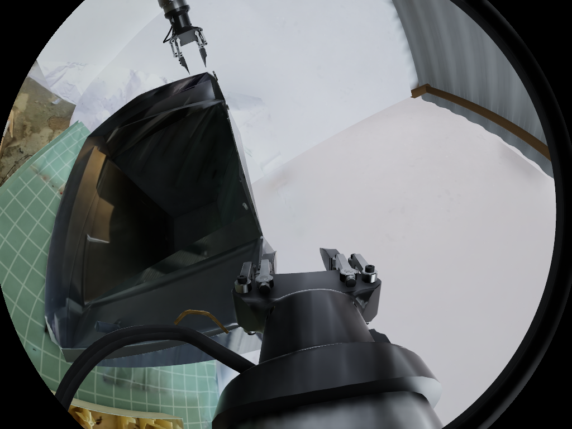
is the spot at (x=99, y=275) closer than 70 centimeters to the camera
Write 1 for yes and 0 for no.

1

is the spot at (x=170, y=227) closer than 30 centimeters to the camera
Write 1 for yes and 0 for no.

0

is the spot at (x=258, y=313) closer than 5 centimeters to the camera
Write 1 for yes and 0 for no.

0

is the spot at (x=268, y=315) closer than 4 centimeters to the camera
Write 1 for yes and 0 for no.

0

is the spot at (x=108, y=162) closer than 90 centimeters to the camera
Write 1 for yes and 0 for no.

1

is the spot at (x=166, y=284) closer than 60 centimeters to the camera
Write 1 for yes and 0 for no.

1

